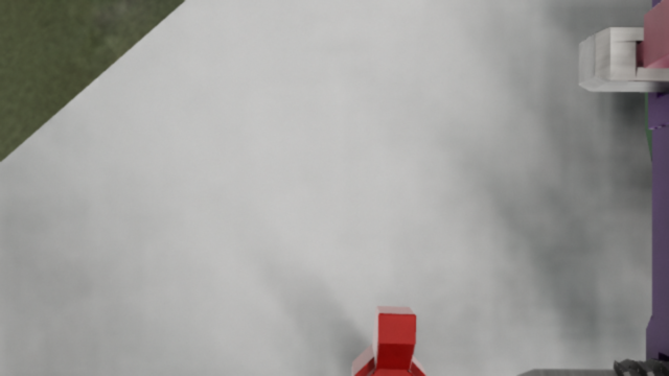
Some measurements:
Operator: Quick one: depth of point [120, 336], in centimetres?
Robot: 21.0 centimetres.
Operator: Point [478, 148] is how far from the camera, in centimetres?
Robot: Around 21.2 centimetres.
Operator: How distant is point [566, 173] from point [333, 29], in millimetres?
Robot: 91 millimetres
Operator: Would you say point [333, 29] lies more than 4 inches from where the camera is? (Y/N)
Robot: Y
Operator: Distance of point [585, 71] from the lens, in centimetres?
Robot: Approximately 14.3 centimetres.
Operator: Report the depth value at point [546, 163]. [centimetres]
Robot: Maybe 21.2 centimetres.
